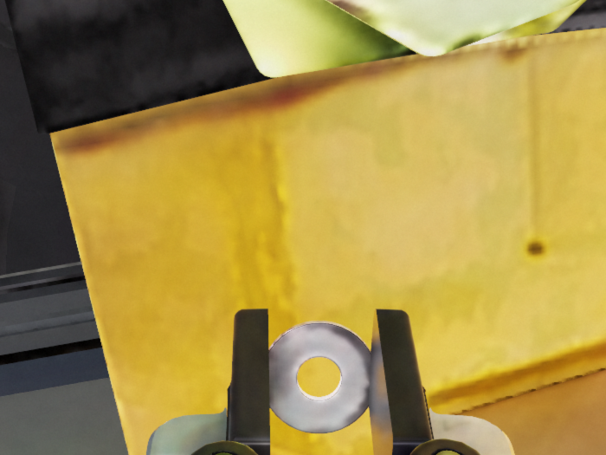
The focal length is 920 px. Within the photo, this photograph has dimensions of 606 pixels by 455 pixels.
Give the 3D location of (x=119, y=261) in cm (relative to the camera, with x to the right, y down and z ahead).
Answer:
(-5.6, 1.0, 27.5)

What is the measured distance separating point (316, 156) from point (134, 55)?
2.36 inches

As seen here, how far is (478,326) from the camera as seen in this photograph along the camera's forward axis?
0.300 metres

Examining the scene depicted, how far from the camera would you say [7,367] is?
117.1cm

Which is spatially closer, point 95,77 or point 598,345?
point 95,77

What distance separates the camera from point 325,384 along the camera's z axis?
30.2cm

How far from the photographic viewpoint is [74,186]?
26.4 centimetres

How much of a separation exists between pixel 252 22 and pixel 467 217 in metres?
0.120

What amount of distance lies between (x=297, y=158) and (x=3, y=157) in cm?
95.6

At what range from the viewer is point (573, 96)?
271 millimetres

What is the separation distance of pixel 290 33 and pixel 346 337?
63mm

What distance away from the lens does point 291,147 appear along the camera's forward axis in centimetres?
26.7

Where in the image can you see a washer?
(343,354)

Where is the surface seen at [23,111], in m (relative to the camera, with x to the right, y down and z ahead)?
(-0.346, -0.144, 1.124)

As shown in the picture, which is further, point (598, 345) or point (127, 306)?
point (598, 345)

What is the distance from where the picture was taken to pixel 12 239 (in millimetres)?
1192

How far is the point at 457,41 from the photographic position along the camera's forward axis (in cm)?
17.7
